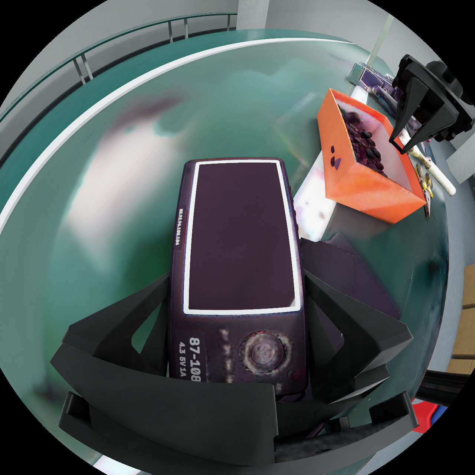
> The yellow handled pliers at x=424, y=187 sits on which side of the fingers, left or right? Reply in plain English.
The yellow handled pliers at x=424, y=187 is positioned to the gripper's right.
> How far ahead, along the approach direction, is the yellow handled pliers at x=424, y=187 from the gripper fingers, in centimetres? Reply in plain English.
Along where the gripper points, the separation between its tips and the yellow handled pliers at x=424, y=187 is 15.3 cm.
